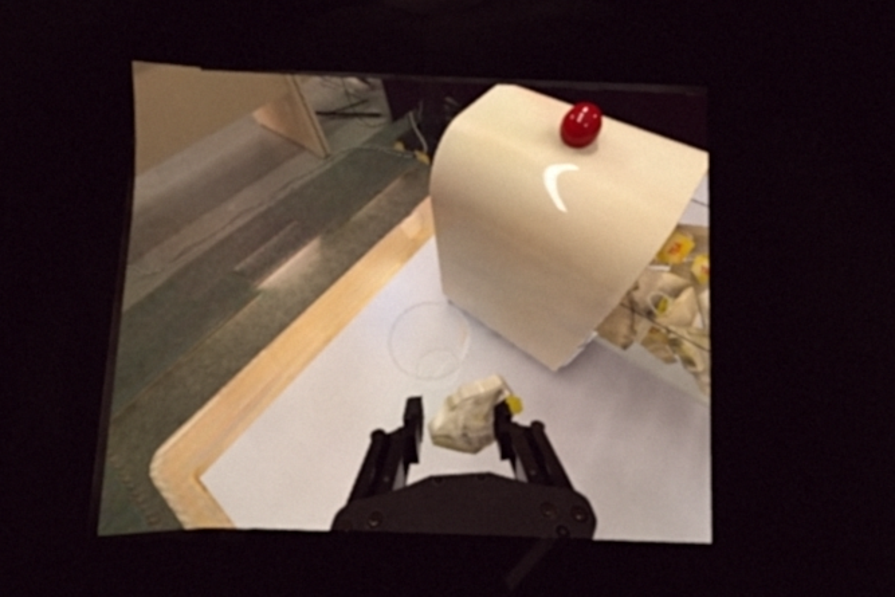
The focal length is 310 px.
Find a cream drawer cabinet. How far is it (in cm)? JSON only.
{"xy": [518, 171], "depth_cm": 19.2}
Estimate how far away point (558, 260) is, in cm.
19.6
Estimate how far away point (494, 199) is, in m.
0.202
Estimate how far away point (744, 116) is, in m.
0.015
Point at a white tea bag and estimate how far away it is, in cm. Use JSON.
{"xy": [471, 421], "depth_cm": 15.4}
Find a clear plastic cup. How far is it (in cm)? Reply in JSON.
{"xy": [426, 333], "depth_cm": 31.9}
